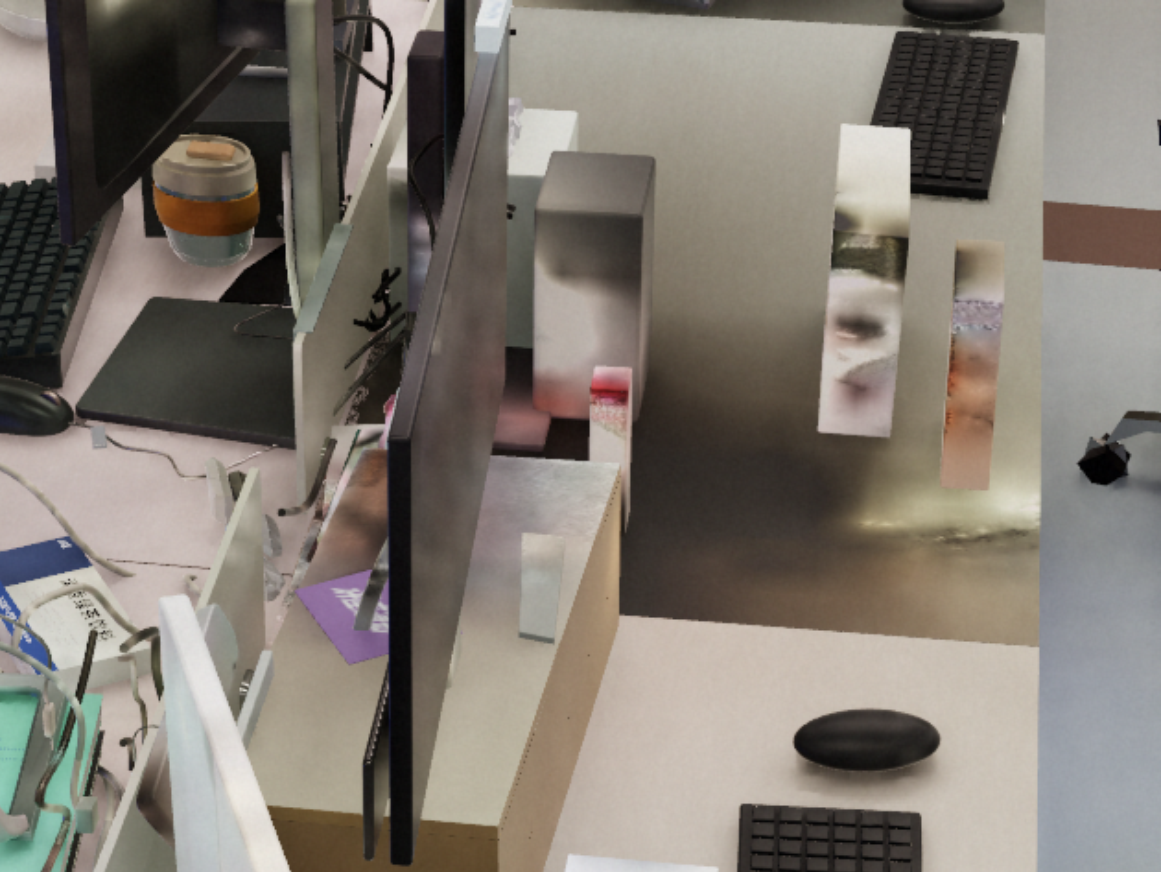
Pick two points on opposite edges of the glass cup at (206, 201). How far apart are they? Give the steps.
True size: about 12.3 cm
Edge pixels: (206, 135), (206, 267)
Size in the image = 267 - 135 = 132 px
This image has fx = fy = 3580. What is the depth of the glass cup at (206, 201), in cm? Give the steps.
Distance from the camera = focal length * true size / size in the image = 3580 * 12.3 / 132 = 333.6 cm
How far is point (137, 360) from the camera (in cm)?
312.2
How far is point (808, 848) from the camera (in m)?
2.481
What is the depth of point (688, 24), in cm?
377.7
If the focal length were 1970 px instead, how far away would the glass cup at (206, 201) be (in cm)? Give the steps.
Distance from the camera = focal length * true size / size in the image = 1970 * 12.3 / 132 = 183.6 cm
